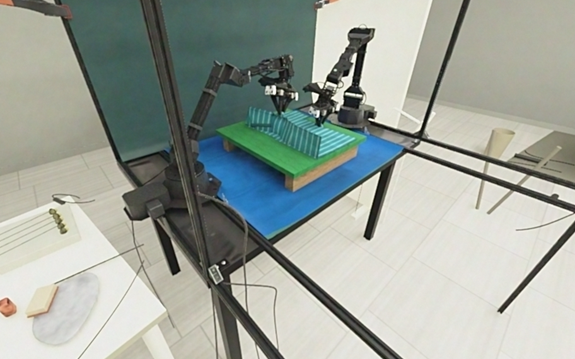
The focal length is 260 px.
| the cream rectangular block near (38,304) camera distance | 53.2 centimetres |
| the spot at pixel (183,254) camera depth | 69.4 centimetres |
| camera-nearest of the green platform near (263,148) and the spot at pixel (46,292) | the spot at pixel (46,292) |
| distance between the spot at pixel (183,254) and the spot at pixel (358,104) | 106.6 centimetres |
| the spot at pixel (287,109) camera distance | 135.9 centimetres |
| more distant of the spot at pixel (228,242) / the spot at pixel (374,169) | the spot at pixel (374,169) |
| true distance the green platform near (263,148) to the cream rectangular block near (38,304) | 73.9 centimetres |
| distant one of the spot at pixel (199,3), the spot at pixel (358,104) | the spot at pixel (358,104) |
